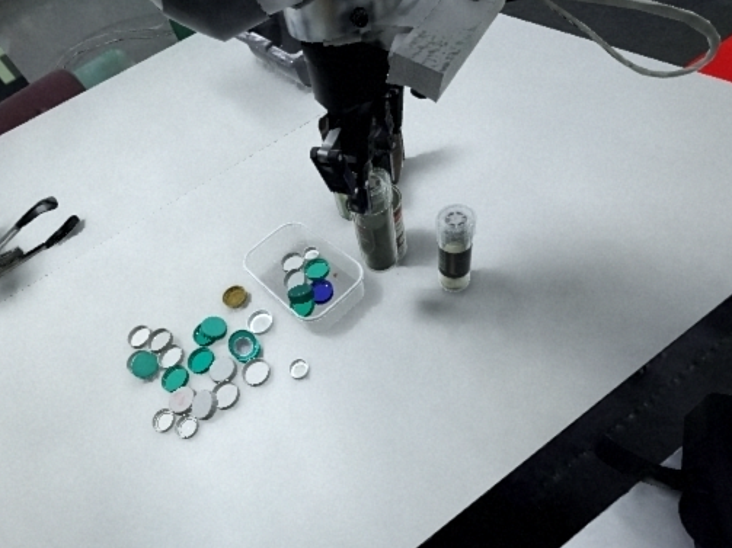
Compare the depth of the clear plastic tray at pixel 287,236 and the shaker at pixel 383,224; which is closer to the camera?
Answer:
the shaker
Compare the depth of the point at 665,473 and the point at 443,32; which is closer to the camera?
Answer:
the point at 443,32
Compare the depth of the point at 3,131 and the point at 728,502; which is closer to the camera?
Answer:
the point at 728,502
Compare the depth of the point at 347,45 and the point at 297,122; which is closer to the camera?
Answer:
the point at 347,45
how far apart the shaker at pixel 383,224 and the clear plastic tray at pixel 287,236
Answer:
around 0.280 m
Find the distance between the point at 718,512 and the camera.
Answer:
around 0.389 m
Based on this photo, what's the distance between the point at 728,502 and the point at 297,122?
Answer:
around 0.893 m
